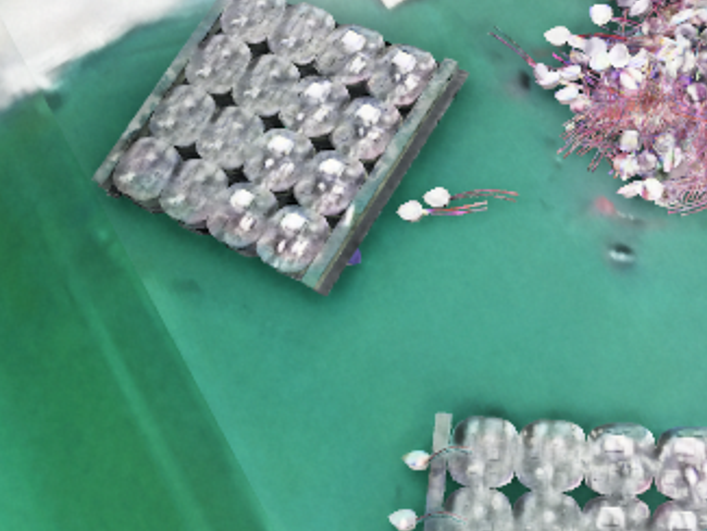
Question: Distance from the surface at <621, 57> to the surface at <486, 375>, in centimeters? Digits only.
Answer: 13.6

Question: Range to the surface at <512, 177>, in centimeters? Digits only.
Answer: 65.5

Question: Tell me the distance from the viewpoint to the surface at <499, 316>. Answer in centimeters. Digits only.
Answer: 63.1

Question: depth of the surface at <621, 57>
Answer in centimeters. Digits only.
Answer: 66.1

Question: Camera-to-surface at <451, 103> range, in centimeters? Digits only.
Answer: 67.6

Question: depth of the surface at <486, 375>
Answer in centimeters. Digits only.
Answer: 62.2

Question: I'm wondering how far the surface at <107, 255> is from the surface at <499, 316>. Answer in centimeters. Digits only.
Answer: 16.0

